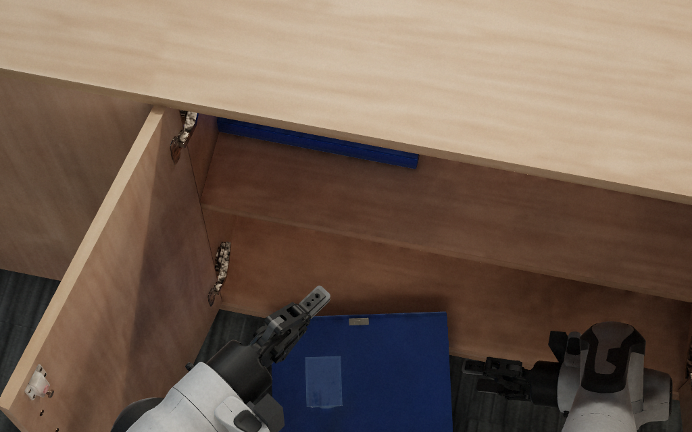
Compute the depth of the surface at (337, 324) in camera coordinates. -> 2.32m.
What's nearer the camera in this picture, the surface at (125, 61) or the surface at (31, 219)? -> The surface at (125, 61).
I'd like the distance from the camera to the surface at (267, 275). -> 2.40m.
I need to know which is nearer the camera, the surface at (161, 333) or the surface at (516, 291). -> The surface at (161, 333).
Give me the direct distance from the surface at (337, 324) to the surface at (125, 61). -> 0.85m.
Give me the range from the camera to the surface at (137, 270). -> 1.76m.
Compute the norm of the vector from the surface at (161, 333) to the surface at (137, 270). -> 0.29m.
